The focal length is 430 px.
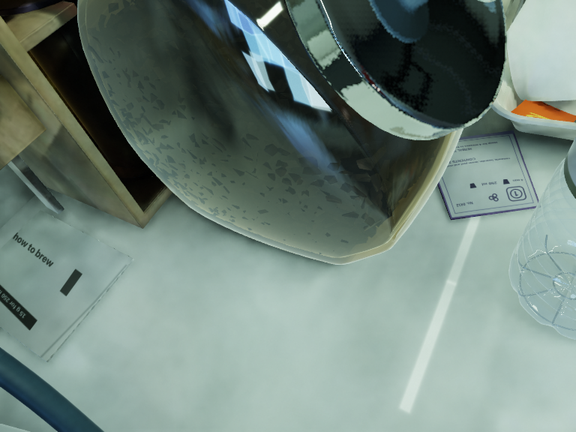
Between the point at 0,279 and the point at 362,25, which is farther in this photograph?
the point at 0,279

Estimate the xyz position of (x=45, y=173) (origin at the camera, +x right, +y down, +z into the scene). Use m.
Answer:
(-0.196, -0.034, 0.344)

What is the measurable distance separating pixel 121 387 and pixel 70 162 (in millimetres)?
152

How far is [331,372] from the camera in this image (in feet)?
0.800

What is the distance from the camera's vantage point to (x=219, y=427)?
23.6cm

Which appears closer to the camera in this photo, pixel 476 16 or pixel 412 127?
pixel 412 127

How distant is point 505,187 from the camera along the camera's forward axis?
0.967 ft

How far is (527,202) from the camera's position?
28.6 centimetres

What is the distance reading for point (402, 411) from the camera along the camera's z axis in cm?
22.6

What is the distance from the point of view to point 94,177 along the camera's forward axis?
0.289 metres

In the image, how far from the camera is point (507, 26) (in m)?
0.334

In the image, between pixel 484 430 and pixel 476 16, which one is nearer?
pixel 476 16

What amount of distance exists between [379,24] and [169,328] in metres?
0.217

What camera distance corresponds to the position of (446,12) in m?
0.180

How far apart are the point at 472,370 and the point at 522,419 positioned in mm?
31

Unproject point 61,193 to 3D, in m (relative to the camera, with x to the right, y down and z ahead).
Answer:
(-0.195, -0.020, 0.366)

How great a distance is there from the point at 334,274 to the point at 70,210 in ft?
0.751
